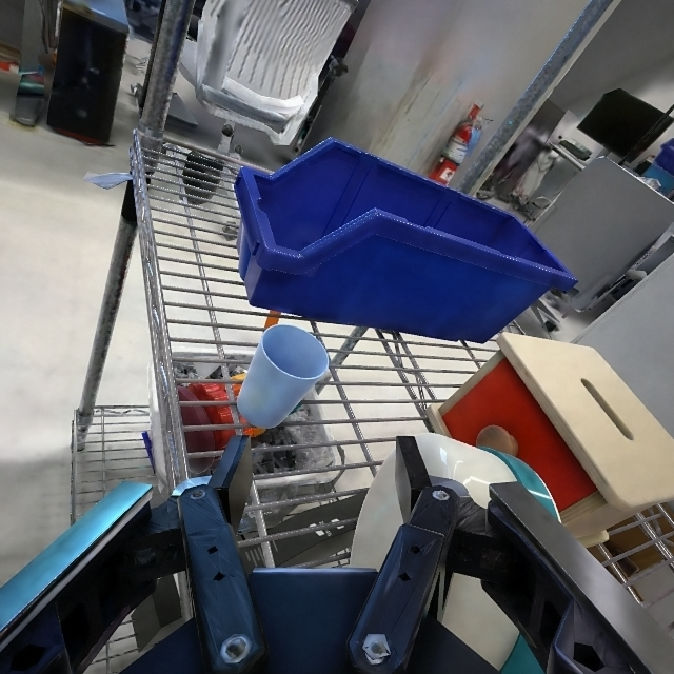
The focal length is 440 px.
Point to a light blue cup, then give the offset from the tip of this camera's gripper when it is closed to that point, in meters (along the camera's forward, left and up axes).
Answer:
(276, 396), offset (0.108, 0.034, 0.008)

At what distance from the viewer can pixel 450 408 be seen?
40.6cm

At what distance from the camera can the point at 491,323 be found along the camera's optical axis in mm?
534

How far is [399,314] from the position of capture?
46.7 cm

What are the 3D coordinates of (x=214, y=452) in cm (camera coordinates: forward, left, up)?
(28.9, 8.1, -7.6)

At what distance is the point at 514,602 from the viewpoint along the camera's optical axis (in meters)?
0.121

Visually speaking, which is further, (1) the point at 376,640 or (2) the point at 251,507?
(2) the point at 251,507

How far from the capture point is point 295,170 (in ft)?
1.417

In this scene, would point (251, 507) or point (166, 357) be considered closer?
point (251, 507)

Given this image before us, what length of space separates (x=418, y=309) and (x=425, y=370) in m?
0.067

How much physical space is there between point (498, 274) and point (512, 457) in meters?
0.255

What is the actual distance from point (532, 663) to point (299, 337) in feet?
0.717

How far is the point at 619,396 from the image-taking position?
15.17 inches

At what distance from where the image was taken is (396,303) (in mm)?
449

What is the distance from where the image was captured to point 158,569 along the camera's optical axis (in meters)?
0.126

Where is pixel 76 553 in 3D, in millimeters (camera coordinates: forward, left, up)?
(103, 61, -51)

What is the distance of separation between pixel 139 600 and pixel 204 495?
0.033m

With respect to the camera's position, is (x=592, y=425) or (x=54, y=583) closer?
(x=54, y=583)

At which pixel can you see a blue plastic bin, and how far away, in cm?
(371, 260), 38.7 cm
